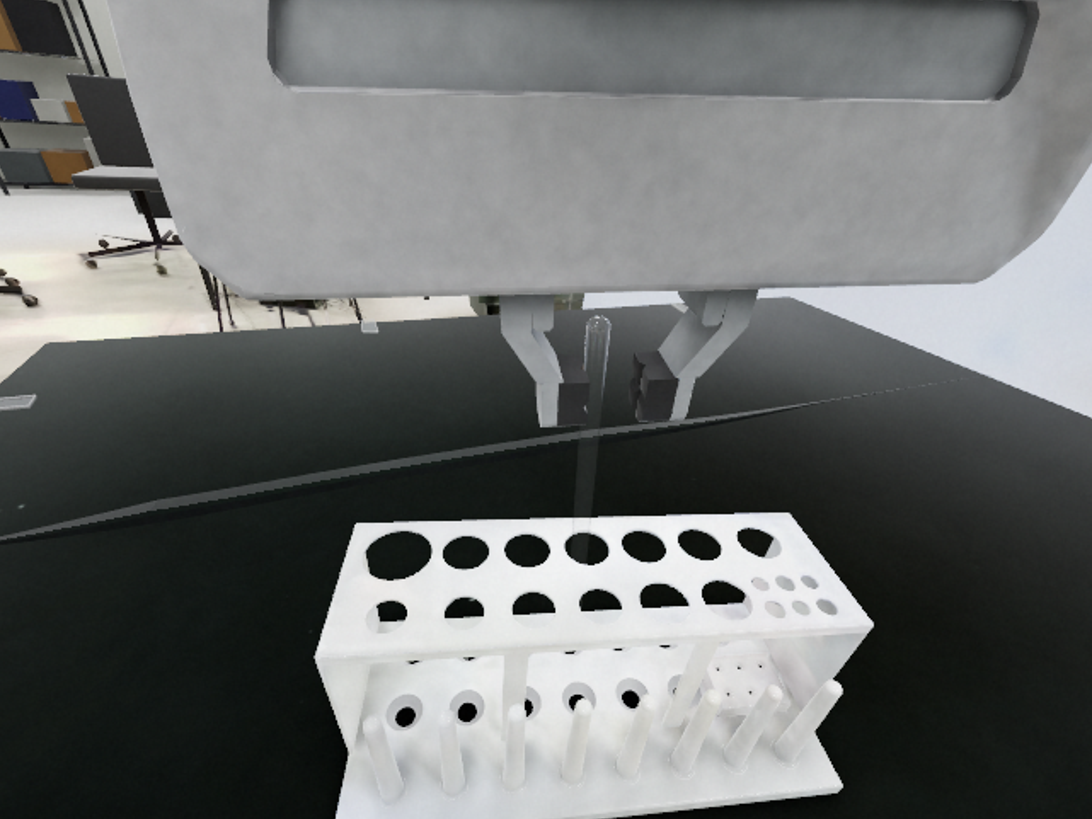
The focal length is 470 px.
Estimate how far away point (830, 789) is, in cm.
22.1
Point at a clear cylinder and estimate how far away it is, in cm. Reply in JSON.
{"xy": [588, 450], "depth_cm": 18.2}
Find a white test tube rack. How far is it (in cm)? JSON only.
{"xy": [796, 627], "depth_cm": 19.9}
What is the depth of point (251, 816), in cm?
20.3
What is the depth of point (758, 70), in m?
0.092
